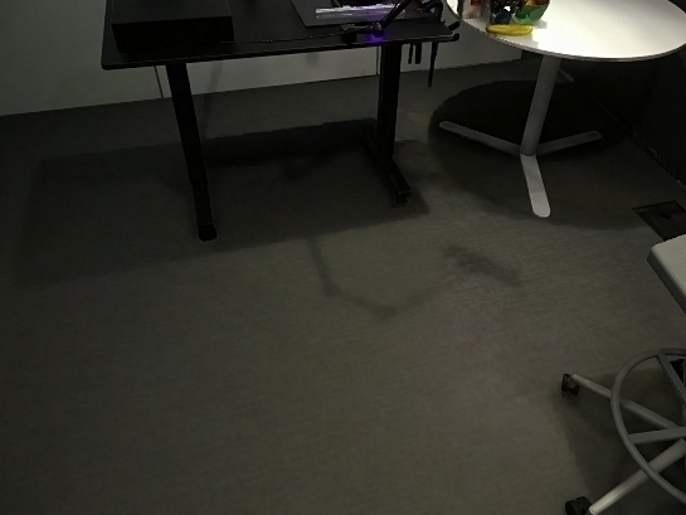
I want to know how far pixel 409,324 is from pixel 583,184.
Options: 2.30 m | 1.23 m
1.23 m
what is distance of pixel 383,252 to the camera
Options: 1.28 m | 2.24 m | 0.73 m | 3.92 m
2.24 m
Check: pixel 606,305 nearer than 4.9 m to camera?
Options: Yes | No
Yes
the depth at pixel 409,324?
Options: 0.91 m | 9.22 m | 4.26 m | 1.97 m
1.97 m
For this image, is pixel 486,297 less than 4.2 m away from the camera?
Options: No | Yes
Yes
